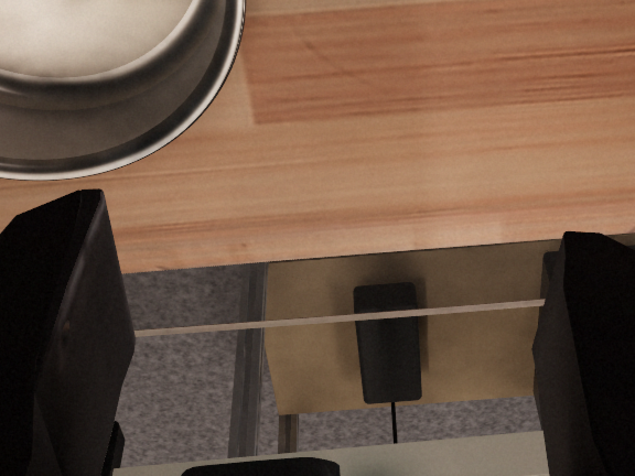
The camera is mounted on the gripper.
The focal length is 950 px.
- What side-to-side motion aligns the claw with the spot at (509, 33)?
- 0.038 meters to the right
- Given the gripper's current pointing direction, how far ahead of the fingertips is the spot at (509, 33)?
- about 0.118 meters
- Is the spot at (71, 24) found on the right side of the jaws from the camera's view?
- no
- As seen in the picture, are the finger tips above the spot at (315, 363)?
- yes
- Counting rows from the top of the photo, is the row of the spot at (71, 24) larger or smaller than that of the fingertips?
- smaller
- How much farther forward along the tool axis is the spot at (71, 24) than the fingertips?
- about 0.111 meters
